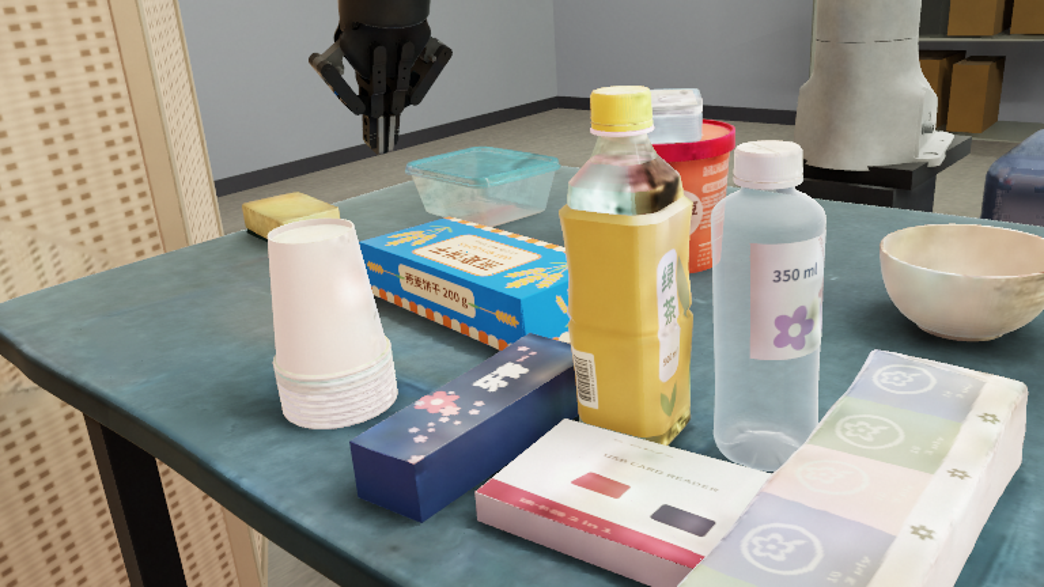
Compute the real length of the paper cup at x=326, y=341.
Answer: about 10.4 cm
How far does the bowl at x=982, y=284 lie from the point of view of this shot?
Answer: about 56.2 cm
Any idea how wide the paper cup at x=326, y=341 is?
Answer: about 6.2 cm
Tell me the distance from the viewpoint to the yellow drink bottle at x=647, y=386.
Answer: about 47.7 cm
